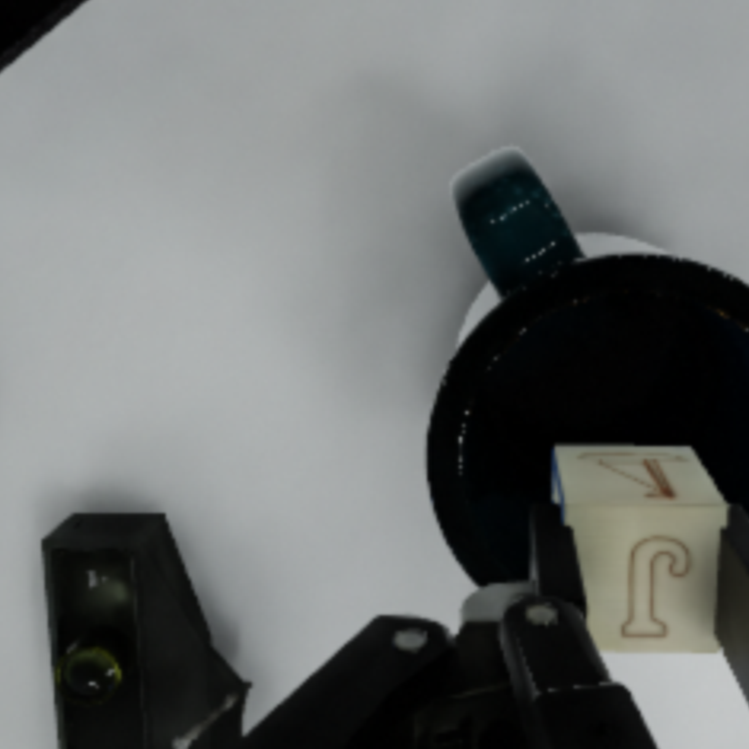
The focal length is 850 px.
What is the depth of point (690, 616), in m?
0.155
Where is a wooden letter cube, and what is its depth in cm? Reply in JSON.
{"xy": [658, 514], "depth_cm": 15.2}
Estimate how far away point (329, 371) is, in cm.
30.2
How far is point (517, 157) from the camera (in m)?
0.226
